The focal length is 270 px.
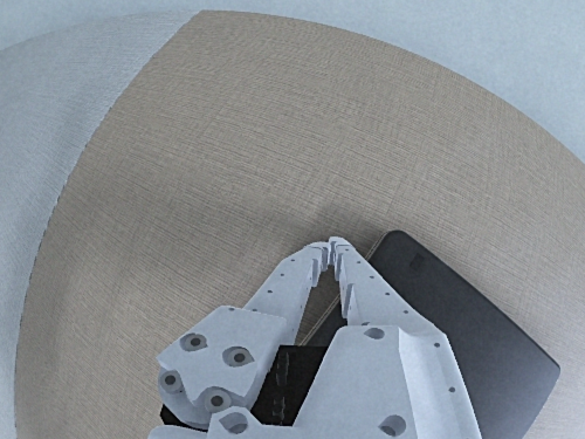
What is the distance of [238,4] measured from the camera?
19.1 cm

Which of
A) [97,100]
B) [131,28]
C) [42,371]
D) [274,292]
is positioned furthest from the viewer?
[131,28]

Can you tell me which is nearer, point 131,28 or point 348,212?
point 348,212

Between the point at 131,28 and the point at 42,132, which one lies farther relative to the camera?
the point at 131,28

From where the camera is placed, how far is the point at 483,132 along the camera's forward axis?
0.475 ft

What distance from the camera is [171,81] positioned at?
17.6cm

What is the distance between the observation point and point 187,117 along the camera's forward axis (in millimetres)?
163

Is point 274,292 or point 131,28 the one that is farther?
point 131,28

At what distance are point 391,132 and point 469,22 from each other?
0.348ft

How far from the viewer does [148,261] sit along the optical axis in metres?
0.14

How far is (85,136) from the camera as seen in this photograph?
0.17 meters

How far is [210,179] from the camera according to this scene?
14.9 centimetres

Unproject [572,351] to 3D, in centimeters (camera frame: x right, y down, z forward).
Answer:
(20.4, 9.2, 9.7)

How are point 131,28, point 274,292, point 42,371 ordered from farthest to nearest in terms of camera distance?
point 131,28 > point 42,371 > point 274,292

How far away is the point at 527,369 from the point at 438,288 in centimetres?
7.9

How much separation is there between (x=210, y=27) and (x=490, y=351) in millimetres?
312

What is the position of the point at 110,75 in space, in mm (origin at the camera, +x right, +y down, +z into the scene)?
(-178, -143, 192)

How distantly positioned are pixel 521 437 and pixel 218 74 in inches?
12.31

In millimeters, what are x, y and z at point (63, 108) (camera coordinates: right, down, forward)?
(-242, -121, 191)

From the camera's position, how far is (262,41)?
17.9 cm

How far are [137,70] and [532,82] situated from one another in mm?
324

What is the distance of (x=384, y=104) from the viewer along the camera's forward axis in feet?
0.51

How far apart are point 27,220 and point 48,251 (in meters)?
0.06
